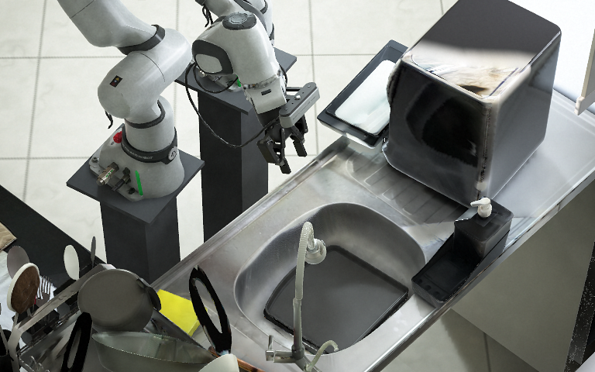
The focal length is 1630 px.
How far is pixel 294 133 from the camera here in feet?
11.248

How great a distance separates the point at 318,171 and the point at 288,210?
13.9 cm

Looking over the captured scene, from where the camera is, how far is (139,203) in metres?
3.755

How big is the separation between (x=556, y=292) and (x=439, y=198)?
26.18 inches

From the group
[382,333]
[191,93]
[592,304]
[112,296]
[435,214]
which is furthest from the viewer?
[191,93]

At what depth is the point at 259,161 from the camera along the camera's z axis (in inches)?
169.18

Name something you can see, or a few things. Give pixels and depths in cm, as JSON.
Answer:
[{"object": "countertop oven", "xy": [441, 130], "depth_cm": 360.2}, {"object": "black soap dispenser", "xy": [469, 229], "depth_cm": 356.0}, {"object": "tap", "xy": [315, 252], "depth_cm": 331.7}]

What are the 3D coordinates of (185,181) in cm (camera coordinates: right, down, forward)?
(-26.1, -1.0, 380.1)

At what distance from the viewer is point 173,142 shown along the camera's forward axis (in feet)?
12.117

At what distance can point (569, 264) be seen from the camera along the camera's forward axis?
4185 mm

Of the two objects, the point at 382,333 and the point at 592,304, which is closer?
the point at 382,333

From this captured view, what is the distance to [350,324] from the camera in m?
3.662

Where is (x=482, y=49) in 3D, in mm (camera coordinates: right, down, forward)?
(402, -296, 3552)

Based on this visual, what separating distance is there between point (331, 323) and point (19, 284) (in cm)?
81.5

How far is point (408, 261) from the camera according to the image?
374.6 centimetres

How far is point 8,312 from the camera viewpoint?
3.711 meters

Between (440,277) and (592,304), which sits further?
(592,304)

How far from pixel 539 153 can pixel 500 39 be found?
0.419m
